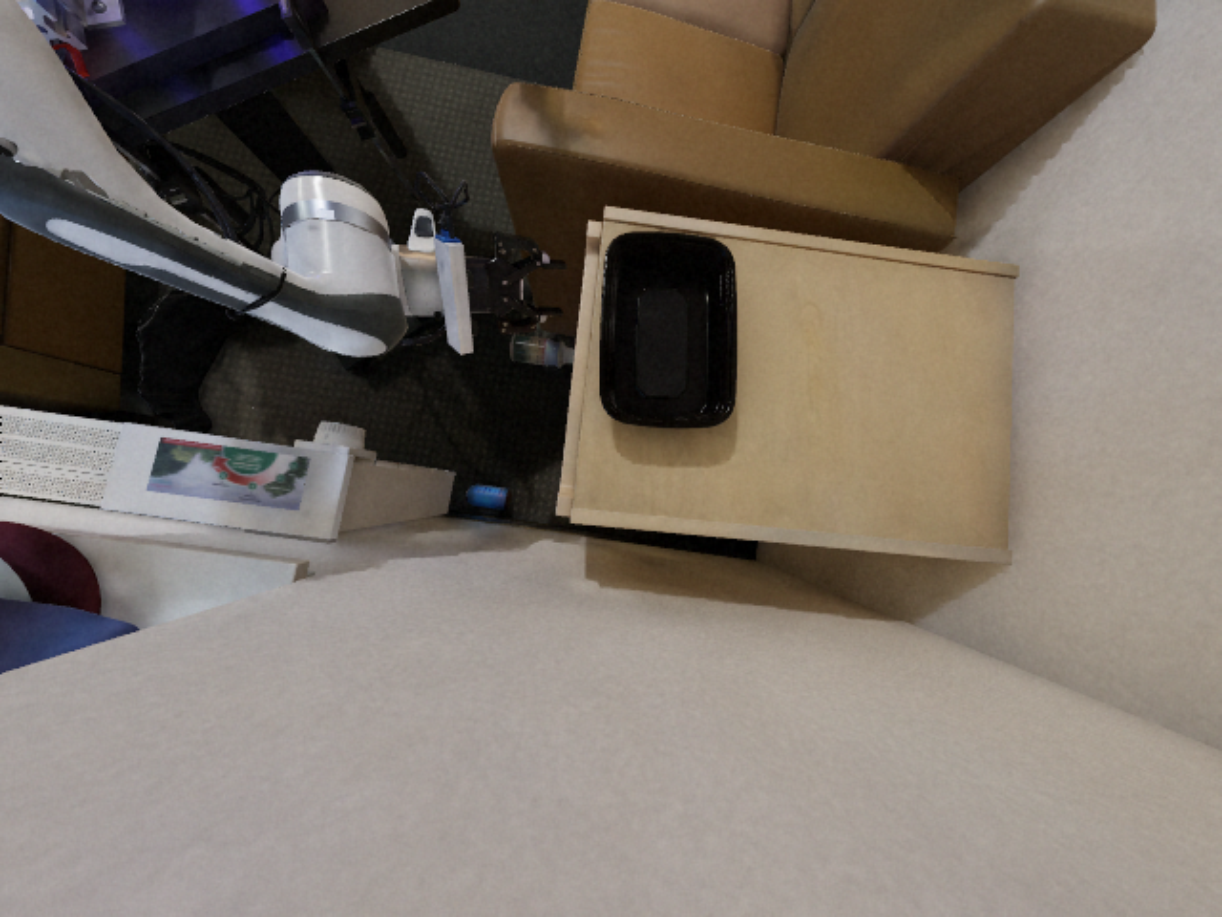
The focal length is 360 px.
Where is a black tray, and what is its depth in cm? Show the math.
Location: (665, 367)
Endpoints: (668, 233), (668, 427)
Apparent size = 427 - 233 = 194 px
True size ≈ 22.4 cm
Distance from the camera = focal length × true size / apparent size = 360 × 22.4 / 194 = 41.6 cm
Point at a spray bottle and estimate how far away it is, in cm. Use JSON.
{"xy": [547, 348], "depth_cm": 109.5}
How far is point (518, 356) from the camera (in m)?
1.10
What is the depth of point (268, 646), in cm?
22.7
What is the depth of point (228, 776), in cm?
13.6
